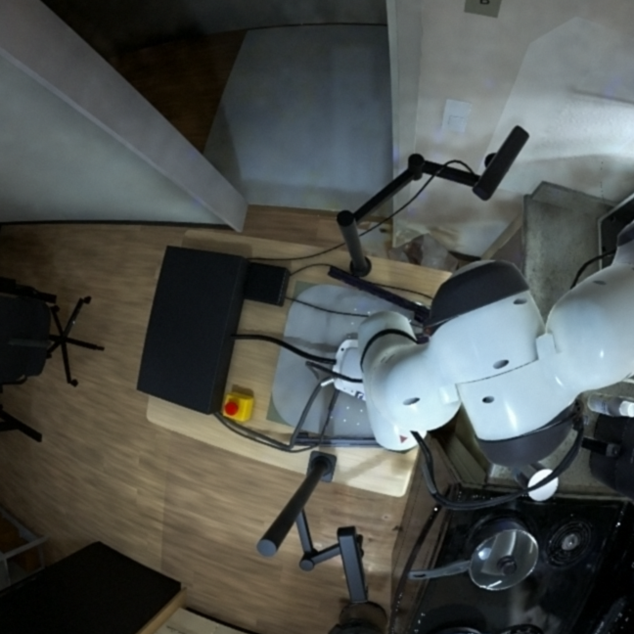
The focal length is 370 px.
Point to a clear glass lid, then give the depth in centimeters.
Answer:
(508, 561), 70.0 centimeters

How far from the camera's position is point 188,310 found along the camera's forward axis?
1.077m

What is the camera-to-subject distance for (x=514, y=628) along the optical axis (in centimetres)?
75.7

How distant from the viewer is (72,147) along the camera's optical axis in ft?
3.562

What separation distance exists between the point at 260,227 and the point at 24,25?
63.26 inches

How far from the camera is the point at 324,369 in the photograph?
28.55 inches

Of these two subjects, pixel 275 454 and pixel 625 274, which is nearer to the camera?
pixel 625 274

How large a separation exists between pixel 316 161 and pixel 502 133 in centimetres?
144.9

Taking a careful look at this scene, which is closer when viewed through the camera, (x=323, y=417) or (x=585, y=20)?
(x=585, y=20)

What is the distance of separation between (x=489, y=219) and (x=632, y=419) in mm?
846

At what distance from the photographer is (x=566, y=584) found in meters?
0.751

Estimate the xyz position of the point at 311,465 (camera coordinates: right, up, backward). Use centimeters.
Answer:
(-1.6, -43.8, -103.9)

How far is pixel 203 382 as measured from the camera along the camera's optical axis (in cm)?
104.5

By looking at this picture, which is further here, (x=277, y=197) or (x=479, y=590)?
(x=277, y=197)

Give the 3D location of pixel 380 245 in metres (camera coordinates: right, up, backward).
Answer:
(0.331, 0.379, -1.910)

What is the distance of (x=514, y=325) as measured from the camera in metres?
0.304

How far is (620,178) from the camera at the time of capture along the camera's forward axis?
0.695m

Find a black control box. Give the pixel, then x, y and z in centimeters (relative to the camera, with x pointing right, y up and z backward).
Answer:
[185, 347], at (-39.6, -9.1, -106.7)

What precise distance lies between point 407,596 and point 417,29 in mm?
1538
